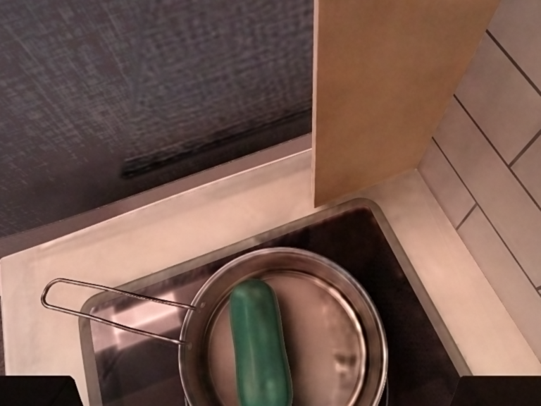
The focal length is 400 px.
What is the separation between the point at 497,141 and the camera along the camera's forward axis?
0.18 m

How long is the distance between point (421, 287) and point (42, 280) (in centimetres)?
23.1

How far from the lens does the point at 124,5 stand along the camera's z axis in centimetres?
23.1

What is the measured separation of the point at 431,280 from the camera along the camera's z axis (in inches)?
9.14

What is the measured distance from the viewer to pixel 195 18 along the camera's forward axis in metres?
0.25

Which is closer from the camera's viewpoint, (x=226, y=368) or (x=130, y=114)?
(x=226, y=368)

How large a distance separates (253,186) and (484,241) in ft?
0.47

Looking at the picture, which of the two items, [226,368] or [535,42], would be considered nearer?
[535,42]

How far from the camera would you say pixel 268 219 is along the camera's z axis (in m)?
0.26

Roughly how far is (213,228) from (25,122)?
0.498ft

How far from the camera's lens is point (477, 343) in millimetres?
215

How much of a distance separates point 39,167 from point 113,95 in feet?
0.30

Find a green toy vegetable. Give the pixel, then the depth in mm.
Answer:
(261, 352), 192 mm

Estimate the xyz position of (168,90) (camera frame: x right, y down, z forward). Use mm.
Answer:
(-76, -83, 296)

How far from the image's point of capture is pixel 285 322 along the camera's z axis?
22.3 centimetres

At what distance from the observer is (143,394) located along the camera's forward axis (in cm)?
21.4

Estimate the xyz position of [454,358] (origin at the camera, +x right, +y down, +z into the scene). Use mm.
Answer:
(97, 82, 209)
